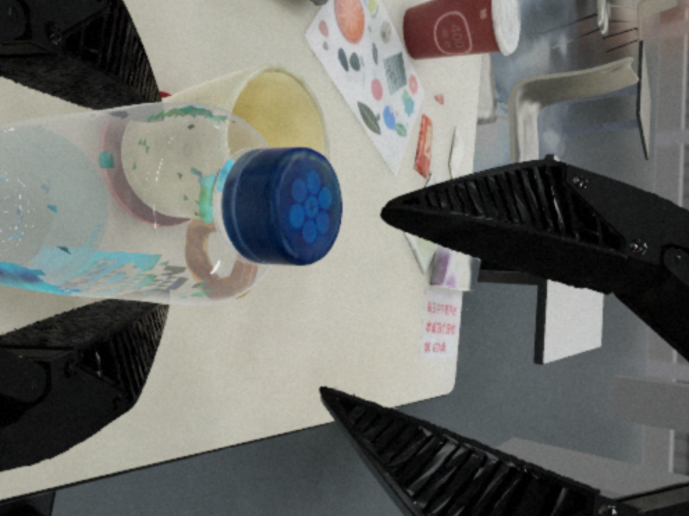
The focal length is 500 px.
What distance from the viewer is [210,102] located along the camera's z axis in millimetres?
263

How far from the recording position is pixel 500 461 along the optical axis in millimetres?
119

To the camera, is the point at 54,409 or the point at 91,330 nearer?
the point at 54,409

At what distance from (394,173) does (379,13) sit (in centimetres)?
18.3

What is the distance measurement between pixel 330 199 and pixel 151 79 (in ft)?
0.264

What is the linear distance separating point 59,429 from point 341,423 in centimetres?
6.7

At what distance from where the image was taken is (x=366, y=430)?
0.128 metres

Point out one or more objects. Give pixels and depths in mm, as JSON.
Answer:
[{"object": "white folded paper", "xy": [460, 143], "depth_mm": 782}, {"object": "red paper cup", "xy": [469, 22], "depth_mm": 575}, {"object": "white illustrated sheet", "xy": [389, 117], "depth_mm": 607}, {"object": "red sachet", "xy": [422, 157], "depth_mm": 680}, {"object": "clear water bottle", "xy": [113, 237], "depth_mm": 128}]

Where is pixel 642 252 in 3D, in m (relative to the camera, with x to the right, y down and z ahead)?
(0.083, -0.002, 0.141)

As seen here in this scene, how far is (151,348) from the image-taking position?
0.165 meters

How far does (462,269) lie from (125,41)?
0.678 meters

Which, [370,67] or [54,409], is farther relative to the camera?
[370,67]

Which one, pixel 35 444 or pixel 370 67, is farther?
pixel 370 67

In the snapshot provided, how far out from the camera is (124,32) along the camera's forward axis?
0.145 m

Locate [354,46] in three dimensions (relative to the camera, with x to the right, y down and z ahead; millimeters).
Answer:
(10, -226, 539)

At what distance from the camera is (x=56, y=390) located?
0.116 meters

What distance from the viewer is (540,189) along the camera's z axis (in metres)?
0.149

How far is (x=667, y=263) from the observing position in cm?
14.1
